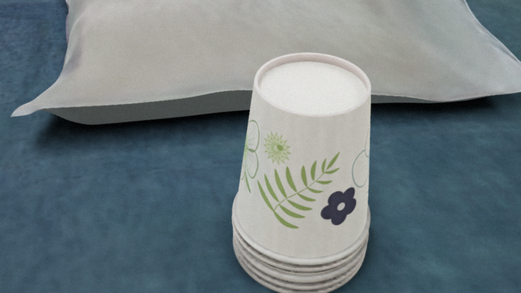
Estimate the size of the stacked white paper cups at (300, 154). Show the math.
Actual span ~ 10.2 cm
Edges: (300, 264), (301, 52)
Span in pixels = sqrt((301 - 300)**2 + (264 - 52)**2) = 212 px
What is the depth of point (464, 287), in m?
0.344
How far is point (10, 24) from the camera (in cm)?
54.8
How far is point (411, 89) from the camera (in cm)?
45.2
